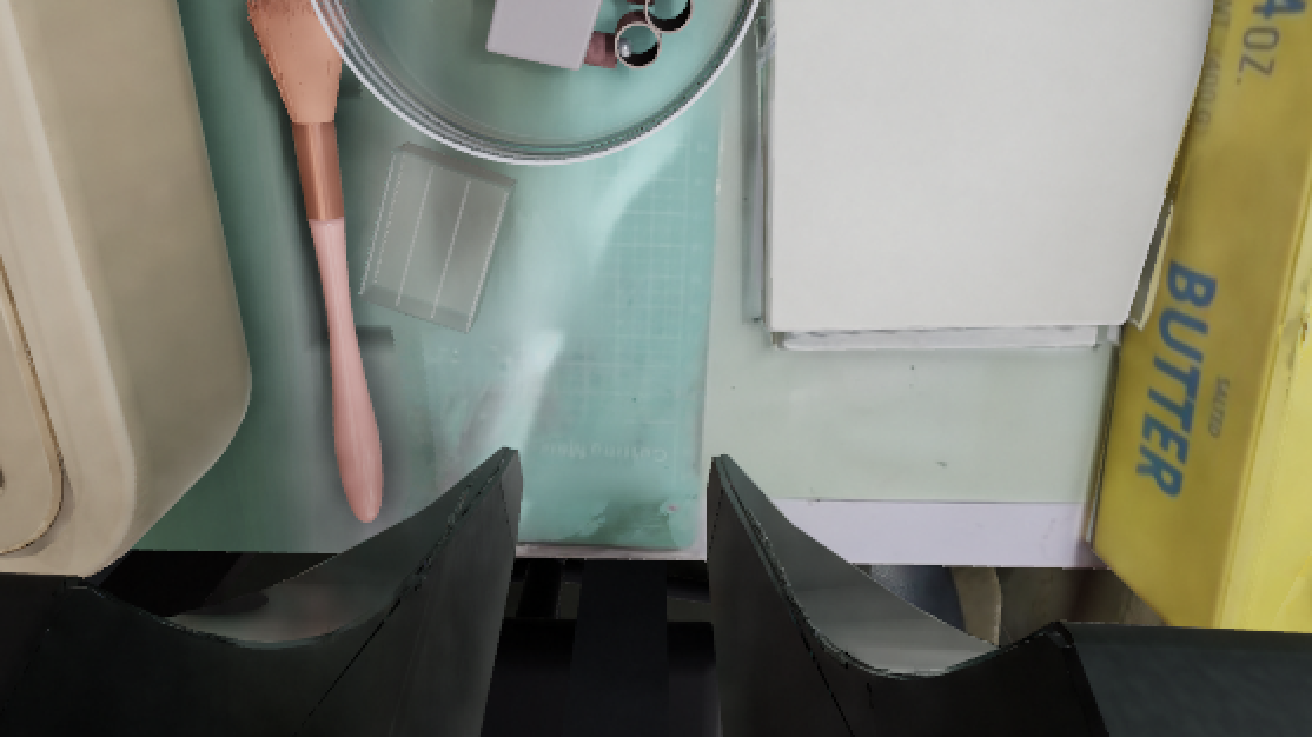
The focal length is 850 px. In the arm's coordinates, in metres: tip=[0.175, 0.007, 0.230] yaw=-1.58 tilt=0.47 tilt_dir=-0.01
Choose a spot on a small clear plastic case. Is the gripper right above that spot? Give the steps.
Small clear plastic case: at (453, 220)
Going straight down, the gripper lands at: (634, 233)
Offset right in the picture: about -0.057 m
Offset up in the picture: about 0.006 m
Picture right, in the arm's axes = (cos(yaw), sin(yaw)) = (cos(-1.58), sin(-1.58)) = (-0.009, -1.000)
Picture up, in the arm's axes = (-sin(yaw), cos(yaw)) = (1.000, -0.009)
Move = offset right * picture right + offset up * picture up = -0.057 * (-0.009, -1.000) + 0.006 * (1.000, -0.009) = (0.007, 0.057) m
New position = tip + move = (0.175, 0.007) + (0.007, 0.057) = (0.182, 0.064) m
Distance to move = sqrt(0.007^2 + 0.057^2) = 0.057 m
Lined up (within 0.02 m)? 0.057 >= 0.02, so no
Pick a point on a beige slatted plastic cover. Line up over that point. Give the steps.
Beige slatted plastic cover: at (109, 161)
Going straight down, the gripper lands at: (634, 233)
Offset right in the picture: about -0.135 m
Offset up in the picture: about 0.029 m
Picture right, in the arm's axes = (cos(yaw), sin(yaw)) = (cos(-1.58), sin(-1.58)) = (-0.009, -1.000)
Picture up, in the arm's axes = (-sin(yaw), cos(yaw)) = (1.000, -0.009)
Move = offset right * picture right + offset up * picture up = -0.135 * (-0.009, -1.000) + 0.029 * (1.000, -0.009) = (0.030, 0.135) m
New position = tip + move = (0.175, 0.007) + (0.030, 0.135) = (0.205, 0.142) m
Distance to move = sqrt(0.030^2 + 0.135^2) = 0.138 m
Already lined up (within 0.02 m)? 0.138 >= 0.02, so no
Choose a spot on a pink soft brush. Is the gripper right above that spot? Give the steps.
Pink soft brush: at (295, 62)
Going straight down, the gripper lands at: (634, 233)
Offset right in the picture: about -0.099 m
Offset up in the picture: about 0.052 m
Picture right, in the arm's axes = (cos(yaw), sin(yaw)) = (cos(-1.58), sin(-1.58)) = (-0.009, -1.000)
Picture up, in the arm's axes = (-sin(yaw), cos(yaw)) = (1.000, -0.009)
Move = offset right * picture right + offset up * picture up = -0.099 * (-0.009, -1.000) + 0.052 * (1.000, -0.009) = (0.053, 0.099) m
New position = tip + move = (0.175, 0.007) + (0.053, 0.099) = (0.228, 0.106) m
Distance to move = sqrt(0.053^2 + 0.099^2) = 0.112 m
Lined up (within 0.02 m)? 0.112 >= 0.02, so no
